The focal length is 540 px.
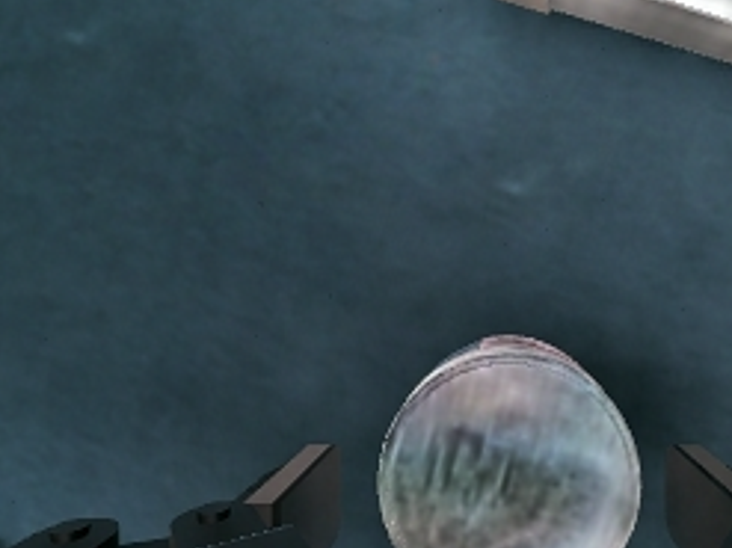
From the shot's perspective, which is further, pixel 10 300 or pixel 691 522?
pixel 10 300

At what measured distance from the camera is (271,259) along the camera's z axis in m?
0.170

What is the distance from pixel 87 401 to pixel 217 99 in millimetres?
98

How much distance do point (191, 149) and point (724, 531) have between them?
6.59 inches

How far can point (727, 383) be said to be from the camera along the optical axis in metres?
0.136

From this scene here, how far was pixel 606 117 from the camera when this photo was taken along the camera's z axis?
145 millimetres

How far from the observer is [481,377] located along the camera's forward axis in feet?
0.386

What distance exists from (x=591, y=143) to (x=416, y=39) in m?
0.060

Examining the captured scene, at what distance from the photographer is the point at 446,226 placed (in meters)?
0.157

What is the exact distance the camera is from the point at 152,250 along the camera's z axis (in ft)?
0.587

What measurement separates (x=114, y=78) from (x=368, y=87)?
7.5 cm

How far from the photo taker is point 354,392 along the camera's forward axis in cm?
16.3

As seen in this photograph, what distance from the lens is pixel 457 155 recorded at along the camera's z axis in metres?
0.156

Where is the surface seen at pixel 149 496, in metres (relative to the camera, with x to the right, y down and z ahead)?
(-0.060, 0.066, 0.179)

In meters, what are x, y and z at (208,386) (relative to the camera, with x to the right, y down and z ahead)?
(-0.043, 0.034, 0.174)

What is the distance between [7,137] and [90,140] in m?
0.025

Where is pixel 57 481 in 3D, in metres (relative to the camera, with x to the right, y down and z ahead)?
(-0.086, 0.062, 0.186)

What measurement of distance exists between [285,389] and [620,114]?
0.418ft

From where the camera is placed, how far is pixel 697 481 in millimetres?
96
